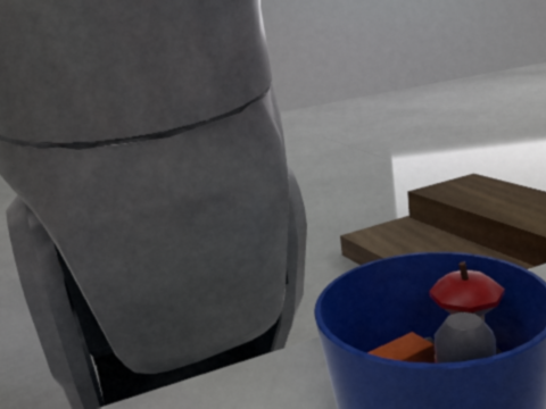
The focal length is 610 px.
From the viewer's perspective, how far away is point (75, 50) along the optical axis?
381 millimetres

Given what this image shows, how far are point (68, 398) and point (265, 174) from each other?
30.4 cm

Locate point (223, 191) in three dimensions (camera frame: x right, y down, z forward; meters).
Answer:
(-0.034, -0.009, 0.429)

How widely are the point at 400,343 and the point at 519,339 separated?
7.0 cm

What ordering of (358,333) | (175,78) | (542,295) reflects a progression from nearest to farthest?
(542,295) < (358,333) < (175,78)

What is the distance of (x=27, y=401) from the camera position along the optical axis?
5.856 feet

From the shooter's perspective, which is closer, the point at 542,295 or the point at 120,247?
the point at 542,295

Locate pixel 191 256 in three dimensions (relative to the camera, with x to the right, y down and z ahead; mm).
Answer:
(-58, 37, 438)

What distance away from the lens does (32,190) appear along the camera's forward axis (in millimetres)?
424

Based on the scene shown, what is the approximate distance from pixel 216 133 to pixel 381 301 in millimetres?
160

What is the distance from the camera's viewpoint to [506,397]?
0.888 feet

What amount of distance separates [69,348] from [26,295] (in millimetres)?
59

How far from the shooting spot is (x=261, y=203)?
45.0 cm

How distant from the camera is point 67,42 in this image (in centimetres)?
37.9

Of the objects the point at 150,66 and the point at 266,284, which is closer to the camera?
the point at 150,66

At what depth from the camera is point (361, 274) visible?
0.37m

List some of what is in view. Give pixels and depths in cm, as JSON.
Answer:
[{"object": "apple core", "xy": [464, 288], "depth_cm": 32.8}]

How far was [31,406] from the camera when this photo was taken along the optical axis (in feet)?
5.78
